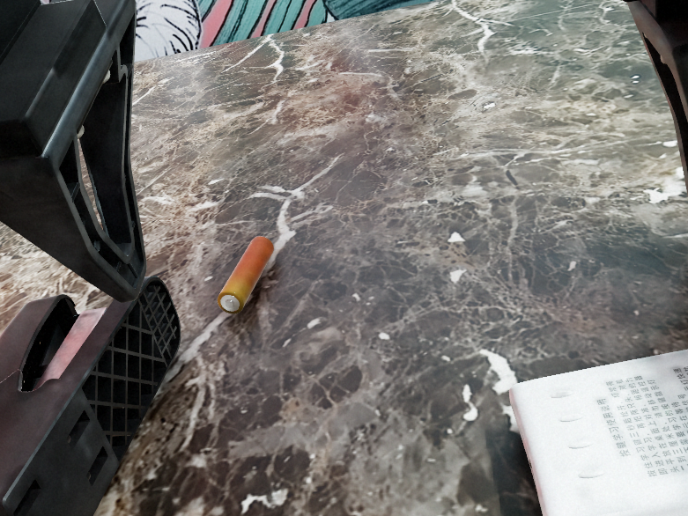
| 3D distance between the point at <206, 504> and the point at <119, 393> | 5 centimeters. |
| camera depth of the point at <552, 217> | 29 centimeters. |
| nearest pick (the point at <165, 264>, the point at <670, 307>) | The point at <670, 307>. |
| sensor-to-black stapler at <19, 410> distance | 20 centimeters. |
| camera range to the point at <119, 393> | 23 centimeters. |
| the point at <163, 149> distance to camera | 48 centimeters. |
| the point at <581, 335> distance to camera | 23 centimeters. |
